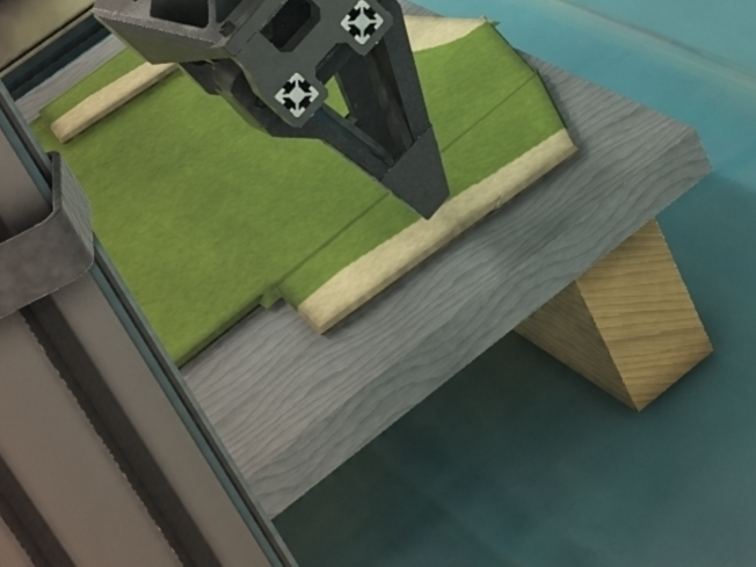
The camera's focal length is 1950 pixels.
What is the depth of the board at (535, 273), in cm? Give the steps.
True size: about 18.2 cm
Endpoints: (321, 479), (689, 126)
Apparent size = sqrt((689 - 321)^2 + (479 - 126)^2) = 510 px
Distance from the camera = focal length * true size / apparent size = 1950 * 18.2 / 510 = 69.6 cm
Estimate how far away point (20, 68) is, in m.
1.216
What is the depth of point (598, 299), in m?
0.730
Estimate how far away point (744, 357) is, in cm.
75.8
